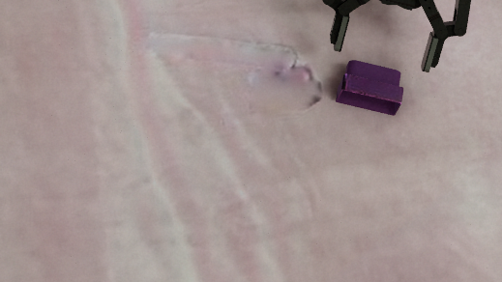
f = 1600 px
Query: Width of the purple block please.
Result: approximately 0.06 m
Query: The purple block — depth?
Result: approximately 1.62 m
